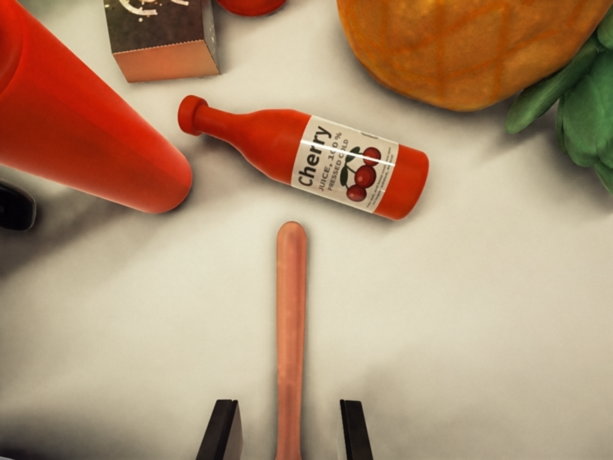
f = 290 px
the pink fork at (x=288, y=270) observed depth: 133mm
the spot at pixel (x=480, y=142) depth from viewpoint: 149mm
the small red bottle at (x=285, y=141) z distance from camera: 115mm
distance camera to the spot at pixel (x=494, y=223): 143mm
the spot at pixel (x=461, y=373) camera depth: 134mm
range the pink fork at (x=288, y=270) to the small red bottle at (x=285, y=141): 57mm
